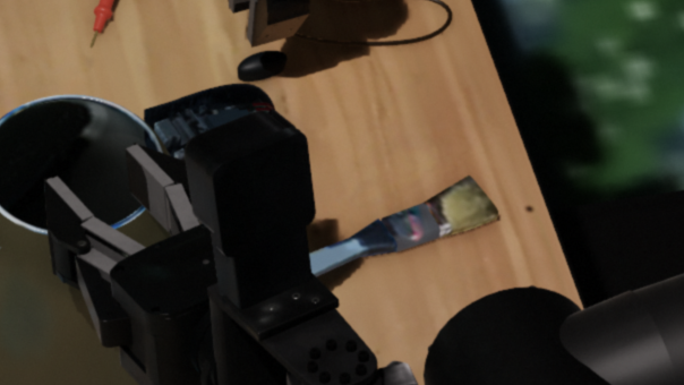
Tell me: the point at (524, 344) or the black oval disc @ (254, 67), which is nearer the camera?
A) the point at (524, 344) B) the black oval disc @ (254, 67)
A) the point at (524, 344)
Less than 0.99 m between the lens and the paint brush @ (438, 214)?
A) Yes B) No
B) No
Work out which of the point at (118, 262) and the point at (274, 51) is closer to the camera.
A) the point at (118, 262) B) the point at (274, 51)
A) the point at (118, 262)
